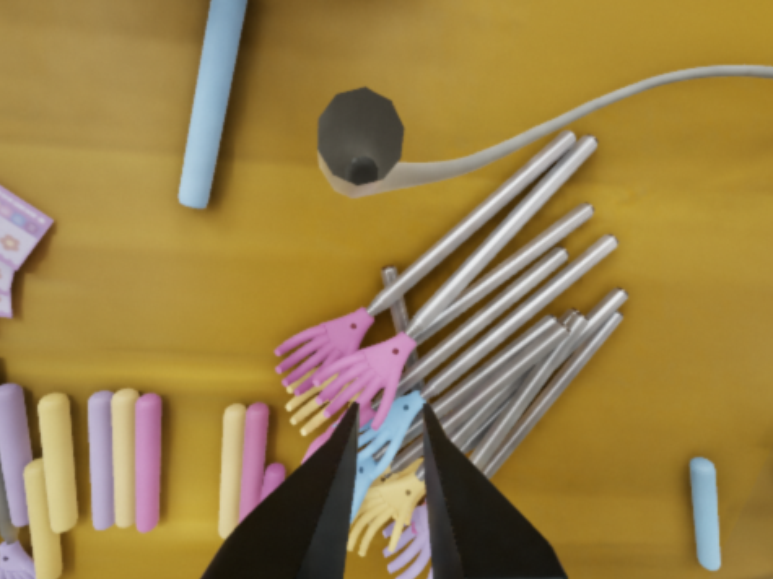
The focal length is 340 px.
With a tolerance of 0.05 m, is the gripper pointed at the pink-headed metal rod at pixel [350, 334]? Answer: yes
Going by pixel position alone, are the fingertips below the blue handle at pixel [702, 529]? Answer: no
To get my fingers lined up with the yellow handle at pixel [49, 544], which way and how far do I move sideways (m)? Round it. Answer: left by 0.23
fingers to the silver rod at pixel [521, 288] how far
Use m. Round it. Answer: 0.10
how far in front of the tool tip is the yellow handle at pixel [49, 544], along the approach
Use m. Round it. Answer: 0.07
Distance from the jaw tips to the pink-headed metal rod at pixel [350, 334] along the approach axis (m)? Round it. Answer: 0.05
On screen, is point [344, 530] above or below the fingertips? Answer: below
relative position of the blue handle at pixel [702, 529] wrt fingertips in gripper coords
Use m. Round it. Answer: right by 0.23, down by 0.13, forward by 0.09
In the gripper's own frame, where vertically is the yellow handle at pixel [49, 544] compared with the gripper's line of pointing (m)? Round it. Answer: down by 0.12
